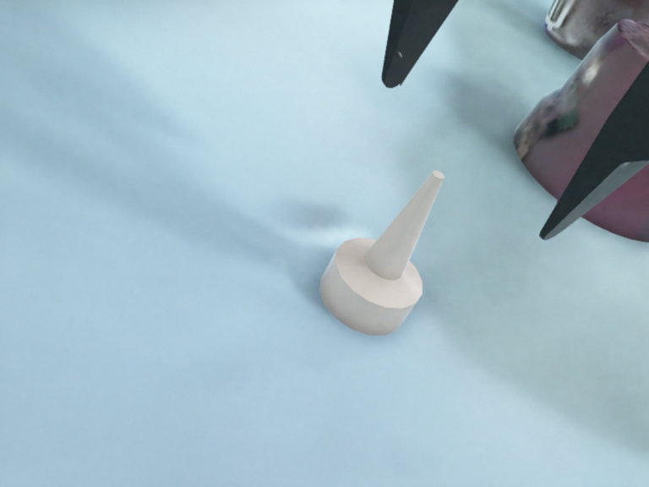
- Depth of pixel x=440, y=407 from the viewer?
1. 20 cm
2. 41 cm
- 1
- Can you measure pixel x=363, y=180 to pixel x=146, y=187?
1. 14 cm
2. 26 cm
3. 8 cm
- 3
- Need the camera-distance difference: pixel x=513, y=169 minus pixel x=237, y=110.
1. 5 cm
2. 9 cm
- 1
- Checking: how far is pixel x=275, y=300 from my camera right now?
1. 20 cm
2. 10 cm
- 1
- Work out how far pixel x=146, y=187 is from the camera's viewpoint.
1. 22 cm
2. 14 cm
- 1
- Would you say pixel x=425, y=352 is behind pixel x=363, y=180, depth-wise, from the camera's view?
1. Yes
2. No
- 2
